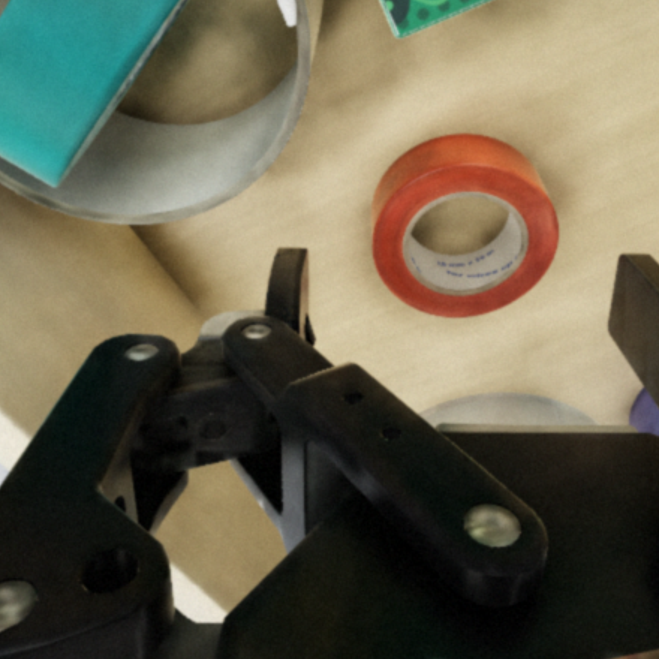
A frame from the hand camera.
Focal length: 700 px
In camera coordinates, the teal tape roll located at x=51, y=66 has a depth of 11.2 centimetres.
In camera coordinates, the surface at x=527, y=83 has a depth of 18.2 centimetres.
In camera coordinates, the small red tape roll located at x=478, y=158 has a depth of 18.0 centimetres.
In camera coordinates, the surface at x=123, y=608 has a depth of 7.5 centimetres.
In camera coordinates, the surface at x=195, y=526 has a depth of 20.2 centimetres.
